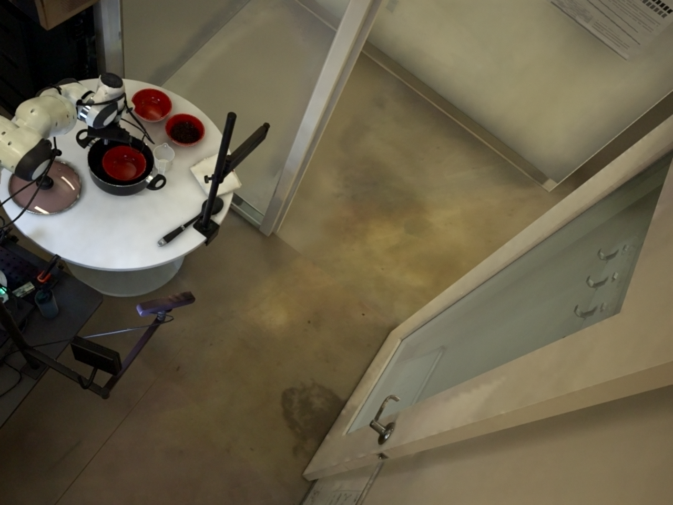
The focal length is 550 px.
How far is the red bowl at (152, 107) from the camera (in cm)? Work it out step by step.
True size ≈ 16.7 cm
Edge pixels: (138, 91), (165, 117)
Size in pixels = √((165 - 138)² + (117 - 91)²) = 37 px
Depth = focal length · true size / size in pixels = 550 · 16.7 / 37 = 248.2 cm
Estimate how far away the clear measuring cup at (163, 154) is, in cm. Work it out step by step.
True size ≈ 10.9 cm
Edge pixels: (162, 144), (166, 170)
Size in pixels = √((166 - 162)² + (170 - 144)²) = 26 px
Depth = focal length · true size / size in pixels = 550 · 10.9 / 26 = 230.6 cm
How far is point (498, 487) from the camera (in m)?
1.305
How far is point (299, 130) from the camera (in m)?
2.350
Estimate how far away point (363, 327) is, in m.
3.086
